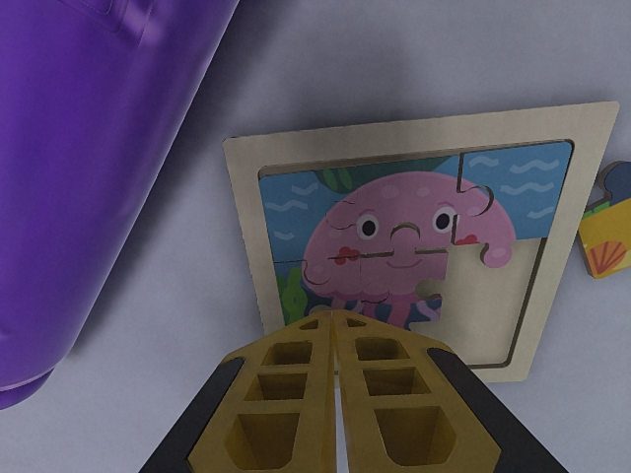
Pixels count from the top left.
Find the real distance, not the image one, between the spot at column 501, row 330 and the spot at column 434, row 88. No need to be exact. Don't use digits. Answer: Nine centimetres
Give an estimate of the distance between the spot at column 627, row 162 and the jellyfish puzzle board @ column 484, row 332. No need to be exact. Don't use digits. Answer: Seven centimetres
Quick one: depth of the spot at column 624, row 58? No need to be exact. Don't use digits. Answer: Seven centimetres
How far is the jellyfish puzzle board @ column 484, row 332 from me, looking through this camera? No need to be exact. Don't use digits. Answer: Eleven centimetres
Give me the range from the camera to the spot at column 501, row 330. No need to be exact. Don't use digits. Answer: Eleven centimetres
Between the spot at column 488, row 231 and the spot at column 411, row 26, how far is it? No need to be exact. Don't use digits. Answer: Six centimetres
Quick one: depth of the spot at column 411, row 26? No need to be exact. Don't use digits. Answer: Seven centimetres
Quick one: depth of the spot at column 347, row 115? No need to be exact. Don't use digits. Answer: Eight centimetres
